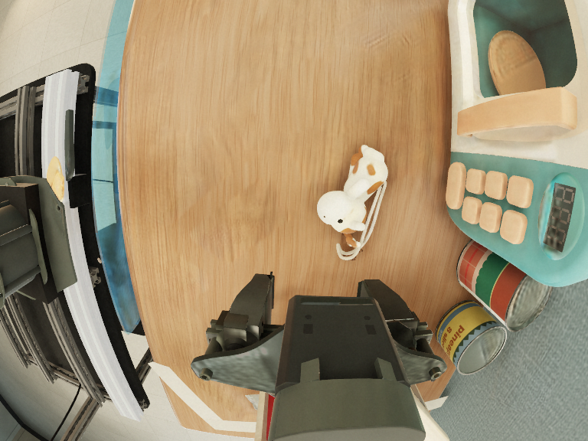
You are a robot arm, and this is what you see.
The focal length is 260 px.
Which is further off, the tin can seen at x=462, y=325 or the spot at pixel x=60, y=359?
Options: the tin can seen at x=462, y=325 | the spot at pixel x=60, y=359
the spot at pixel x=60, y=359

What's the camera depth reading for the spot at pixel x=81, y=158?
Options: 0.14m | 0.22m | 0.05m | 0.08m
0.22m

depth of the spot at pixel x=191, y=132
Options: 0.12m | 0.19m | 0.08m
0.19m

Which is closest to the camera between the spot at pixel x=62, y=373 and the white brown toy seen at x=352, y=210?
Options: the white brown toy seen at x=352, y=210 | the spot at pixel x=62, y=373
the white brown toy seen at x=352, y=210

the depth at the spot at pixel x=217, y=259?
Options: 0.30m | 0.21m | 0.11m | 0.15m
0.21m

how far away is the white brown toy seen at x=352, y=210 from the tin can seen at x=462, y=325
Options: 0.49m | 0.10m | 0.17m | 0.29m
0.17m

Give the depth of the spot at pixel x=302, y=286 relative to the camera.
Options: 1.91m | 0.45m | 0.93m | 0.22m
0.22m

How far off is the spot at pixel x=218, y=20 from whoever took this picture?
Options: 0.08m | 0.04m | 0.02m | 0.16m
0.16m

